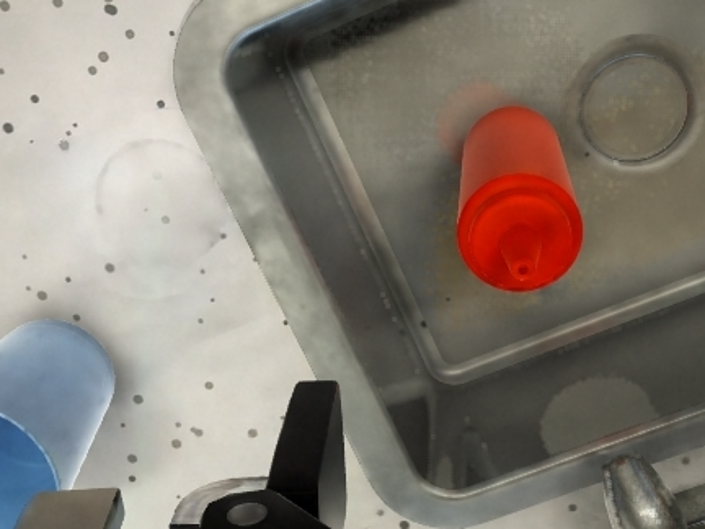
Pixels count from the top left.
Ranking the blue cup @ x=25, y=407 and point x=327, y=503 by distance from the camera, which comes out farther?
the blue cup @ x=25, y=407
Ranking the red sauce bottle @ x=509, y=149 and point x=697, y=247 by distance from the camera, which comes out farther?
point x=697, y=247
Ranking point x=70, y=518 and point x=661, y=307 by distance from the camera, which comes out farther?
point x=661, y=307
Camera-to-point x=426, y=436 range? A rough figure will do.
about 34 centimeters
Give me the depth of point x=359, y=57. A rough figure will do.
about 34 centimeters
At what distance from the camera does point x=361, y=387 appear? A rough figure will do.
about 31 centimeters
